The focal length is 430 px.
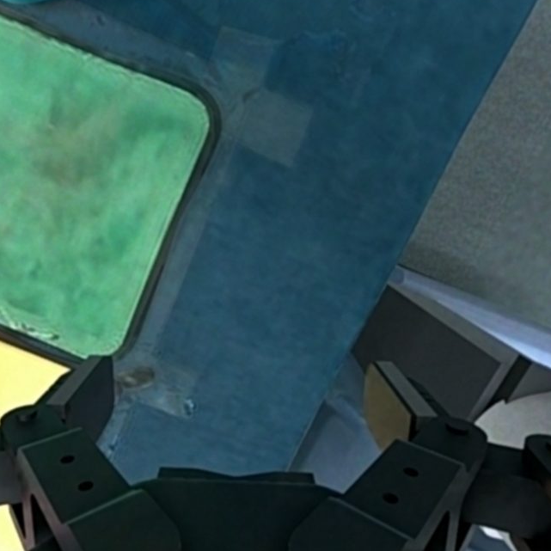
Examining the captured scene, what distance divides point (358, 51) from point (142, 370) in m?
0.356

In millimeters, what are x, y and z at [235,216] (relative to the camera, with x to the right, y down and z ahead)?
(-40, -55, 403)

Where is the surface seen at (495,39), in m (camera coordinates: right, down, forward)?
(0.179, -0.197, 0.391)

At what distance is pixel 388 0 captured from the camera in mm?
377

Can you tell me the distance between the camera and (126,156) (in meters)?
0.380

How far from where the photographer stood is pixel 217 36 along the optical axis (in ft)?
1.213

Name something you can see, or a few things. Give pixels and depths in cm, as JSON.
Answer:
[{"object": "yellow mat", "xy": [40, 349], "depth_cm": 40.8}, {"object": "green mat", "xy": [43, 83], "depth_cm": 36.0}]

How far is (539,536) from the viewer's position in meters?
0.099

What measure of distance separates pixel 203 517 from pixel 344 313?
0.367 m

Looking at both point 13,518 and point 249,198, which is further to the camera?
point 249,198

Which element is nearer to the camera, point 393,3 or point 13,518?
point 13,518

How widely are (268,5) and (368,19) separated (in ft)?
0.277

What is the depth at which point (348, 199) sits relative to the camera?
0.408 meters

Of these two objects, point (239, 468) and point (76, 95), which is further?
point (239, 468)

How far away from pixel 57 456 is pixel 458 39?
1.420ft

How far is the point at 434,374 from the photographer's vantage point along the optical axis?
549 millimetres

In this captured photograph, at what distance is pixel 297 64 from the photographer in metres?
0.380

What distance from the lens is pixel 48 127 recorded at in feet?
1.209
